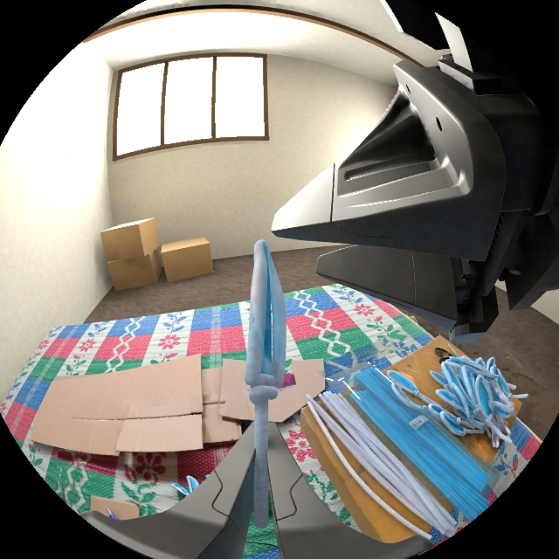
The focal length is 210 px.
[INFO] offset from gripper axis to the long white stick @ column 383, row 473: Right by 147 mm / down by 205 mm.
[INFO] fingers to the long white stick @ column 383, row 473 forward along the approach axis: 66 mm.
